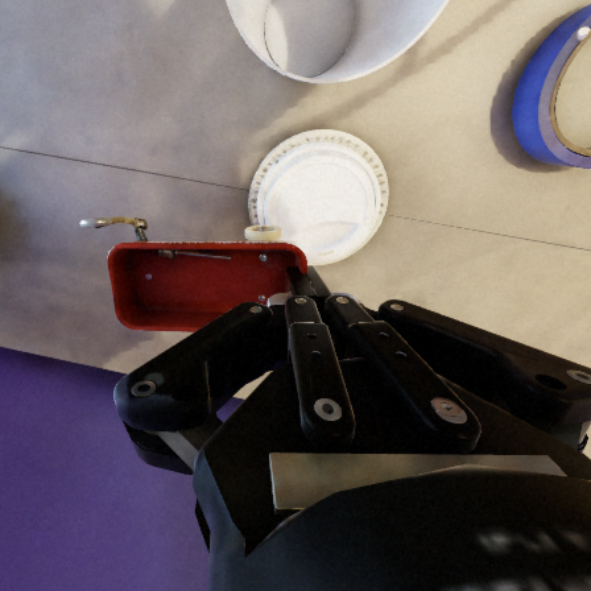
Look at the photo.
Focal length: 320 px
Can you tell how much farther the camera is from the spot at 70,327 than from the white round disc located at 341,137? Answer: Around 61 mm
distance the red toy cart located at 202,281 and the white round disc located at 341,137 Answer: Around 144 mm
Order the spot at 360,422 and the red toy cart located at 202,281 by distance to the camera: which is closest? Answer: The spot at 360,422
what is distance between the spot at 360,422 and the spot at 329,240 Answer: Around 187 mm
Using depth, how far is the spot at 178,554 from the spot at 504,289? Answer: Around 331 mm
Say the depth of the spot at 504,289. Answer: Around 310 mm
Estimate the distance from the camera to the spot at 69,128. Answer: Around 206 mm
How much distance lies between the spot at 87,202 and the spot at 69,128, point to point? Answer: Around 59 mm
